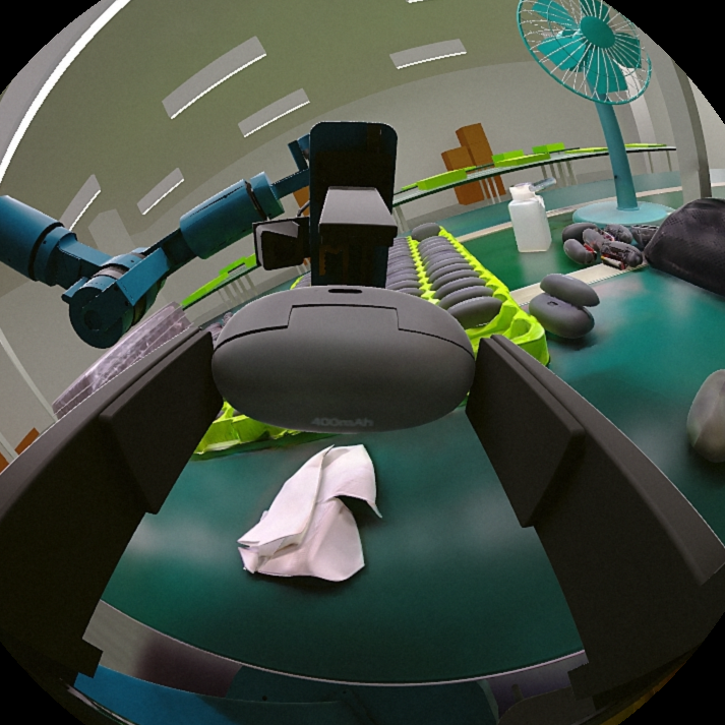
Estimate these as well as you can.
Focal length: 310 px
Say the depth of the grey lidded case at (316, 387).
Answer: 6.1 centimeters
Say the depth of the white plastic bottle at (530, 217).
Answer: 37.5 centimeters
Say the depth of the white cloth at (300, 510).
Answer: 17.2 centimeters
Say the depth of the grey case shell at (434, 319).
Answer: 7.4 centimeters
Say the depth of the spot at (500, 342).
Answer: 6.8 centimeters
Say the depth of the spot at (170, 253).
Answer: 32.6 centimeters
